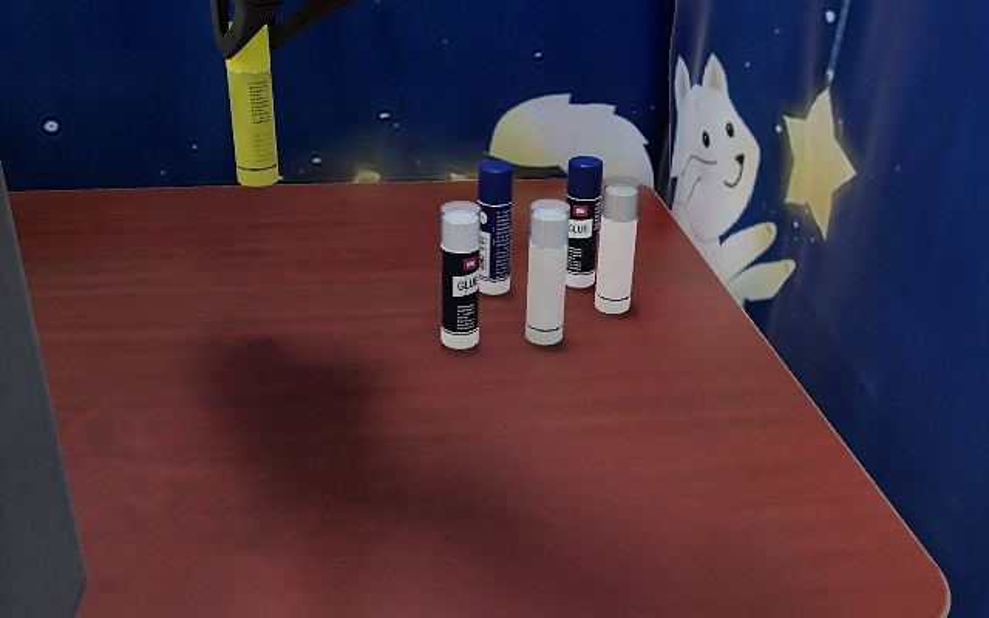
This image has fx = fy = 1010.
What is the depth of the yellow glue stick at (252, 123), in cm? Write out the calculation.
Actual span ≈ 6.9 cm
Edges: (249, 72), (257, 186)
Span in pixels = √((257 - 249)² + (186 - 72)²) = 114 px
Depth = focal length · actual span / span in pixels = 1010 · 6.9 / 114 = 61.1 cm
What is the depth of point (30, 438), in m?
0.23
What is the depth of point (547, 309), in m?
0.66
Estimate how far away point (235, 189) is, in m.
0.92
